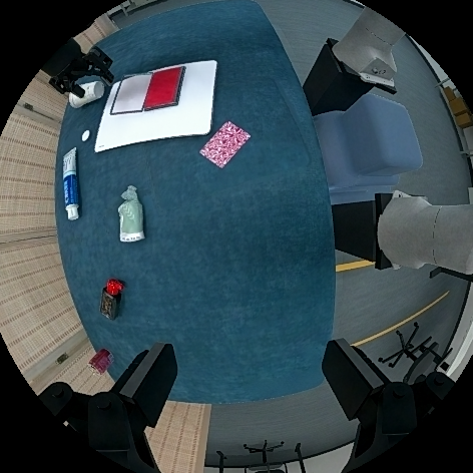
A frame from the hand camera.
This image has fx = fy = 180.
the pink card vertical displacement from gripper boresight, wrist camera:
Up: 21.9 cm
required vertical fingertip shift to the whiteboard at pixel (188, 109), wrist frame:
Up: 29.8 cm
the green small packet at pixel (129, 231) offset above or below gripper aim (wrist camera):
Up: 5.3 cm
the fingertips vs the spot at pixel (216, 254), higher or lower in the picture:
Lower
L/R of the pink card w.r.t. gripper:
Left
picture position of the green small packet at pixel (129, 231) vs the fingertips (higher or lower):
Higher
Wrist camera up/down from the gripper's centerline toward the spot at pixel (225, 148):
Up
